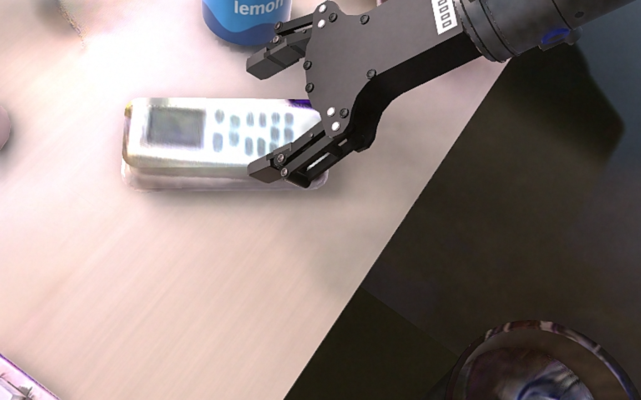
Pixel (393,53) lies at roughly 33.5 centimeters from the camera.
The picture puts pixel (435,346) at a depth of 116.3 centimeters.
Along the camera's viewing axis, pixel (332,356) is 113.2 centimeters out.
The distance between the lens and pixel (329,61) is 36.4 centimeters.
